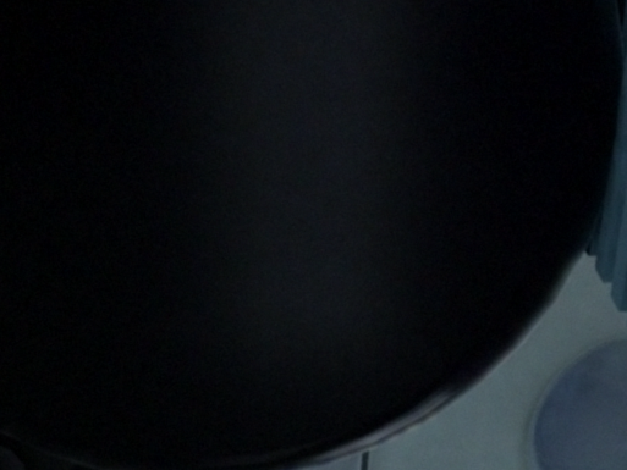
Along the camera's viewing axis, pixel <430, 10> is 0.089 metres out.
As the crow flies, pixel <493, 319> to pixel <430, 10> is 0.023 metres.
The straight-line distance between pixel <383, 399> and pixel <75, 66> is 0.033 metres.
